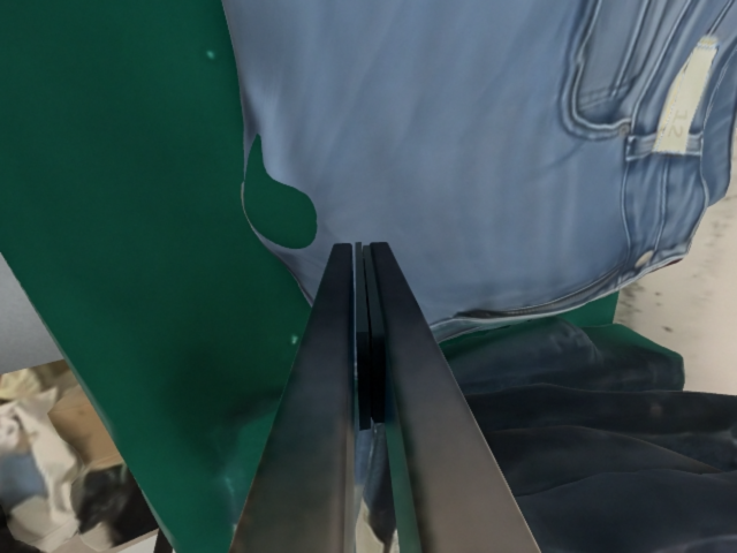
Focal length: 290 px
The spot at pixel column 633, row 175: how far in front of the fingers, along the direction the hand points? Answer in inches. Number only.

4.0

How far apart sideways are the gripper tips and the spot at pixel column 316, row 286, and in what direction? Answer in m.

left: 0.024

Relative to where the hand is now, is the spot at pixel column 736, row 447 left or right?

right

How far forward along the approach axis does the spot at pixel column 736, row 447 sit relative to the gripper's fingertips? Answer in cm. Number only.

5.3

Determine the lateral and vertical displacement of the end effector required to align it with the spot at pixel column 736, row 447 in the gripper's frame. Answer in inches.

right: 11.0 / down: 6.5

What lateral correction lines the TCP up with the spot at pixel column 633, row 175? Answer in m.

right: 0.177

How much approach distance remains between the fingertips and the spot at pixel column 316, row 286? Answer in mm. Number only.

61

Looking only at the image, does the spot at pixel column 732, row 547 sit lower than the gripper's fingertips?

yes

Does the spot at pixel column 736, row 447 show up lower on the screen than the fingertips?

yes

